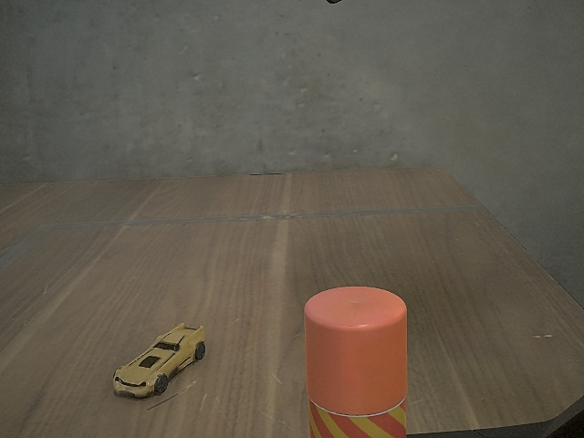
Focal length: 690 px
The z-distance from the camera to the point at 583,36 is 92.0 cm.
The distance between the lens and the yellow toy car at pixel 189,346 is 43.3 cm.
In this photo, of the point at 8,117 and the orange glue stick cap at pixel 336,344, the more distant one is the point at 8,117.
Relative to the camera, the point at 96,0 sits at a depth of 92.6 cm.
